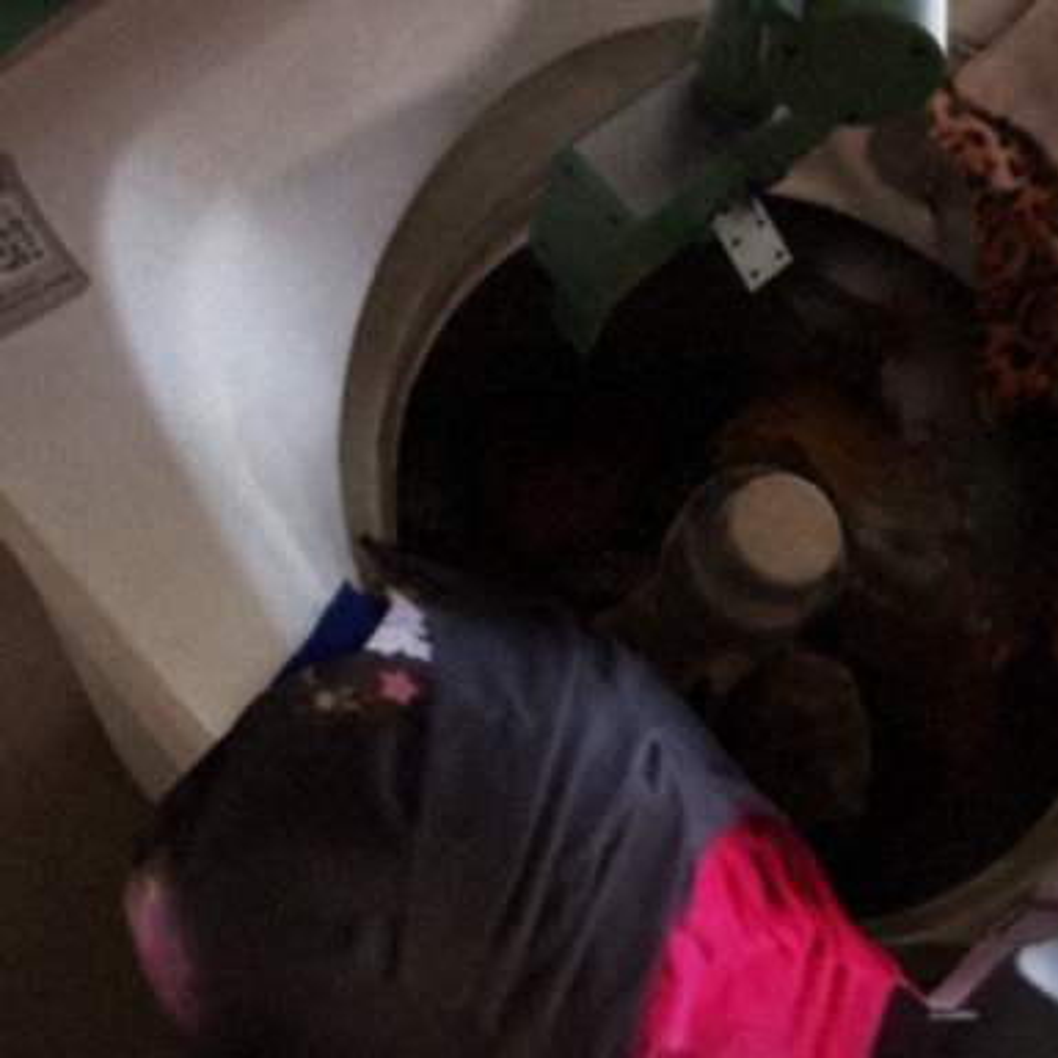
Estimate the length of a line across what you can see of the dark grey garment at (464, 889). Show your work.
True span ≈ 15.1 cm
Edges: (230, 730), (641, 1010)
Span in the image = √((641 − 230)² + (1010 − 730)²) = 497 px
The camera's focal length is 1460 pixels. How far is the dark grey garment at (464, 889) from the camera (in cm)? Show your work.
Distance from the camera = focal length × true span / span in the image = 1460 × 15.1 / 497 = 44.4 cm
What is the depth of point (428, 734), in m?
0.448
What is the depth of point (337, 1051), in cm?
42.2
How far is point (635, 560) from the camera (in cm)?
118.3
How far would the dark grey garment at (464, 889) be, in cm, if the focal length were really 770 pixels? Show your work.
Distance from the camera = focal length × true span / span in the image = 770 × 15.1 / 497 = 23.4 cm
